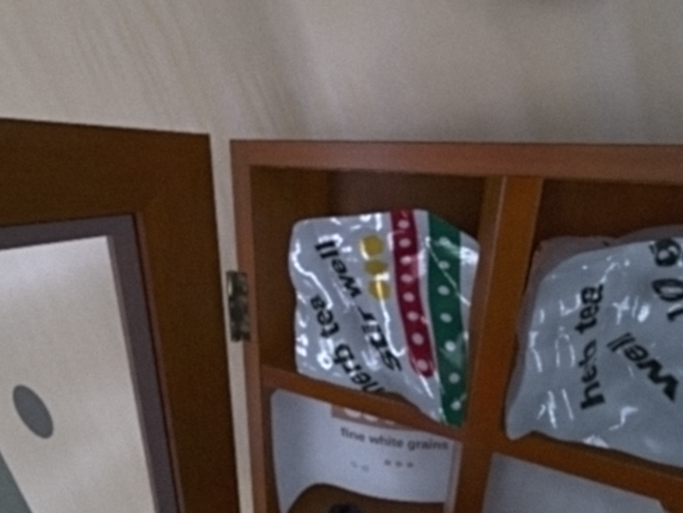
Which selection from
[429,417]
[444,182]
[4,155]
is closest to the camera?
[4,155]

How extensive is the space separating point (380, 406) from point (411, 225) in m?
0.05

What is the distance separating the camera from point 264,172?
3.19 inches

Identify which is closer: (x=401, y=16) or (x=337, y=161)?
(x=337, y=161)

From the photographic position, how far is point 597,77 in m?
0.08

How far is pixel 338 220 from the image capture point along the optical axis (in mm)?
77

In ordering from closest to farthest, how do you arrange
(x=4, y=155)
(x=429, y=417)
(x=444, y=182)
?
(x=4, y=155) → (x=429, y=417) → (x=444, y=182)

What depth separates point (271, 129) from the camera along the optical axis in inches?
4.90

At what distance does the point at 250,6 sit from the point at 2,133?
99mm

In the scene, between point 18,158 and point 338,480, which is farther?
point 338,480

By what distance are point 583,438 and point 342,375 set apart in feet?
0.17

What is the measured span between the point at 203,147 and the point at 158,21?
0.10 metres

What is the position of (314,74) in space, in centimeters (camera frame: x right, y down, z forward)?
(-0.9, -6.7, 11.2)

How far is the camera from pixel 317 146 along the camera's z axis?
68mm

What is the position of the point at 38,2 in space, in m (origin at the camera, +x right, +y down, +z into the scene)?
(-0.143, -0.122, 0.150)

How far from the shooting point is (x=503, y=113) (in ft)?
0.31

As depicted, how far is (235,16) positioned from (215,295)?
10.6 centimetres

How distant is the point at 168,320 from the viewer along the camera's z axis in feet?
0.26

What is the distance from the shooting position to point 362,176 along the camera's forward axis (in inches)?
4.47

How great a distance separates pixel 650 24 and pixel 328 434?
15.3 centimetres

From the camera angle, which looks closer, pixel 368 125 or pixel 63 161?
pixel 63 161

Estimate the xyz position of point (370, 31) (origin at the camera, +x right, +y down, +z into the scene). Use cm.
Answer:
(1.0, -7.6, 10.2)

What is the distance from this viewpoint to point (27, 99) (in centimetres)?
17.1
